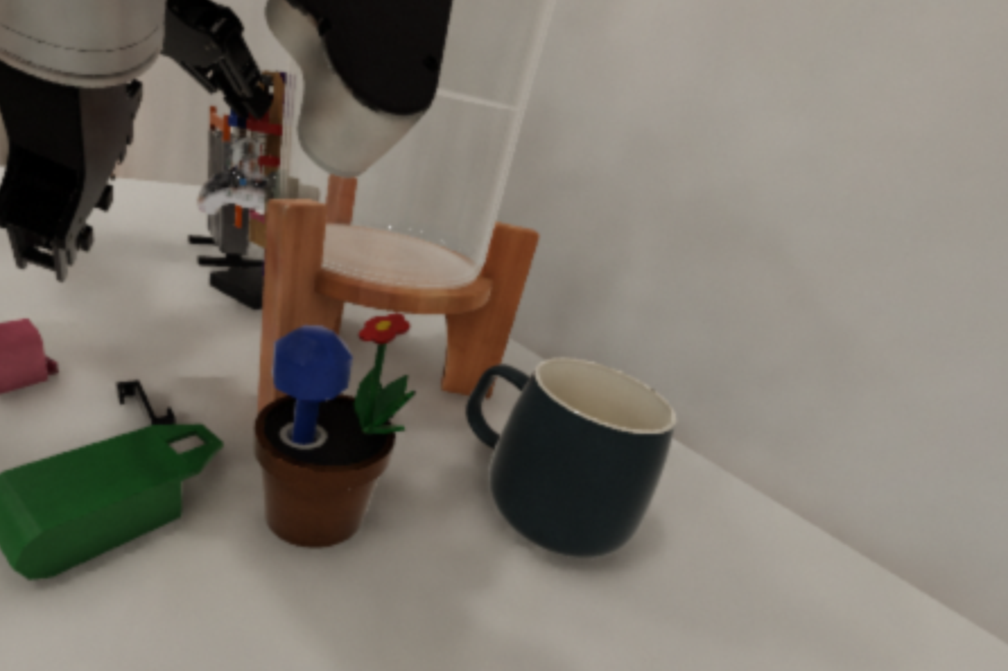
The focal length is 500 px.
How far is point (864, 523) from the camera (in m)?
0.355
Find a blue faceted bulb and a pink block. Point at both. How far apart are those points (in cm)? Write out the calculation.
Blue faceted bulb: pixel (303, 364), depth ≈ 20.4 cm
Pink block: pixel (14, 355), depth ≈ 29.0 cm
Difference in the image plane ≈ 19.2 cm
Depth difference = 29.0 - 20.4 = 8.6 cm
Total distance = √(difference in the image plane² + depth difference²) = √(19.2² + 8.6²) = 21.0 cm
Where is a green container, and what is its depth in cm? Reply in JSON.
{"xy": [98, 486], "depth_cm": 21.5}
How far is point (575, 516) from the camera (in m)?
0.251
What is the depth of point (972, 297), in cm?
30.1
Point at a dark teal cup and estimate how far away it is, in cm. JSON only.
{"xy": [557, 489], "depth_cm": 25.1}
